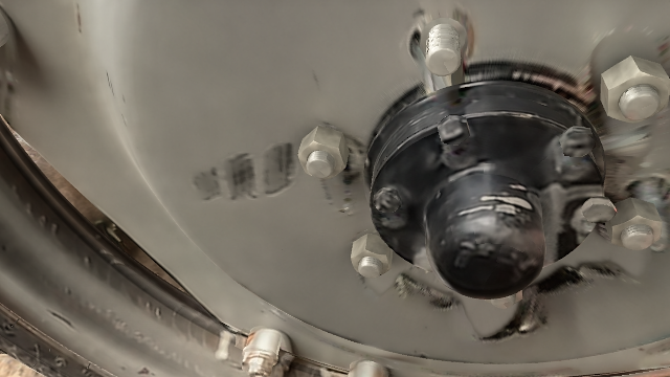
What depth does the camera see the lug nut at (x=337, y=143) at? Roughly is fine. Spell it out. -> Nine inches.
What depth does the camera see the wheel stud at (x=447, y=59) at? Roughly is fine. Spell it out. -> Seven inches.
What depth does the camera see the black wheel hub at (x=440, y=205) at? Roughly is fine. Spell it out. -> Eight inches.
